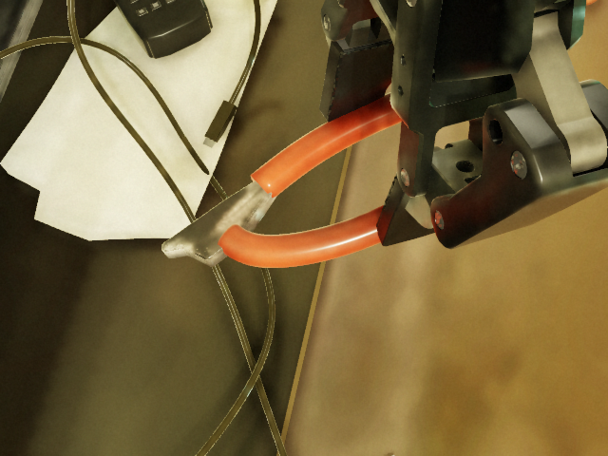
* **which nearer the usb cable @ (187, 209) or the red handled pliers @ (326, 140):** the red handled pliers
* **the surface at (252, 237) compared to the surface at (309, 279), nearer:** the surface at (252, 237)
* **depth at the surface at (576, 386):** 44.0 centimetres
* **the surface at (534, 438) camera range:** 43.1 centimetres
* **distance from camera to the surface at (500, 322):** 45.7 centimetres
* **the surface at (273, 315) z distance from camera:** 45.8 centimetres
